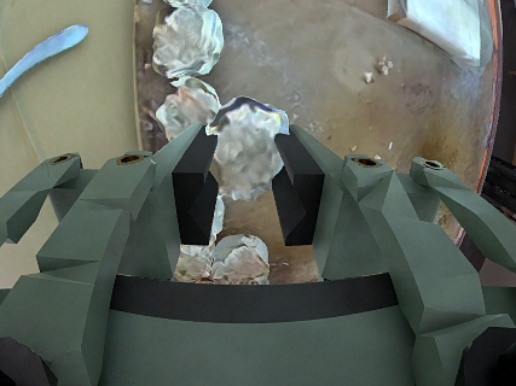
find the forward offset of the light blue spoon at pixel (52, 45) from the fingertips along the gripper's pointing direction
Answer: About 47 mm.
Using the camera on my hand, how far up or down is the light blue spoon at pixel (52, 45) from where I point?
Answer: Up by 67 mm.
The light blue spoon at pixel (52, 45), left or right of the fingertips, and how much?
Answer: Left by 134 mm.
